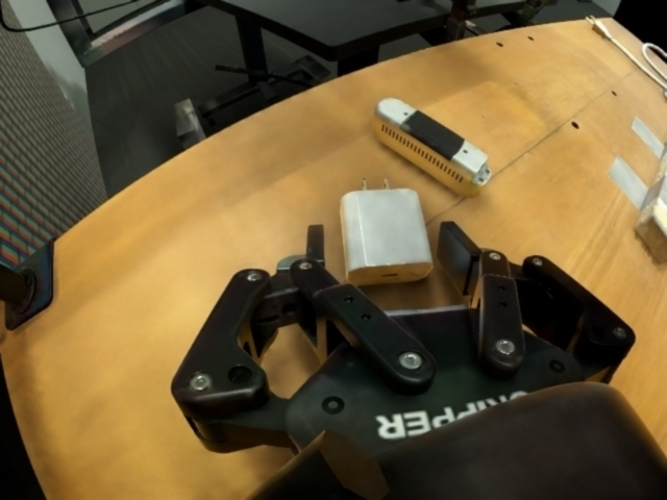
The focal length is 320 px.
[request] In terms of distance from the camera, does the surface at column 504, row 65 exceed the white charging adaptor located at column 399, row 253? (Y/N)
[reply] Y.
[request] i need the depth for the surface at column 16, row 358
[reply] 14.2 cm.
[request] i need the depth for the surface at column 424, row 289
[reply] 16.8 cm.
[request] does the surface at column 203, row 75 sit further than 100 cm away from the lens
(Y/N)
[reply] Y.
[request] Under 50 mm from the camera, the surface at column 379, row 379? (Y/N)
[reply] N.
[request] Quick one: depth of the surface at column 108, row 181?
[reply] 113.0 cm.
